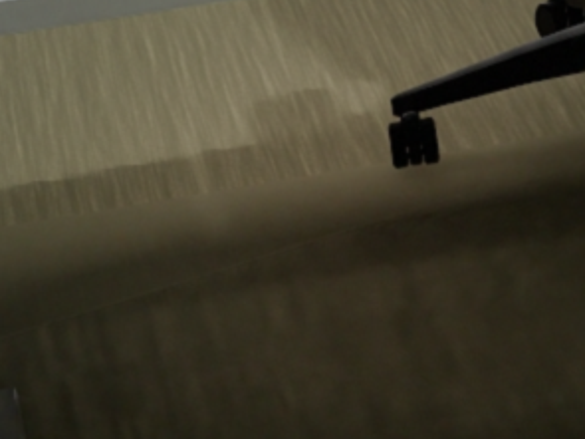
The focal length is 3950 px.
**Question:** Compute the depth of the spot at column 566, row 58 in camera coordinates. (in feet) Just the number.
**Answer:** 14.5

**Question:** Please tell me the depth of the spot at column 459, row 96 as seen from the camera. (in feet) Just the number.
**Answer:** 14.5

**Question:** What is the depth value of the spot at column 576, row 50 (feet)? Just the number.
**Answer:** 14.4

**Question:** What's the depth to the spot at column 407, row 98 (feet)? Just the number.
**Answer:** 14.5

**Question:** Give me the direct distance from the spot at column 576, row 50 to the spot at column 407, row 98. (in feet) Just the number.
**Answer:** 0.6

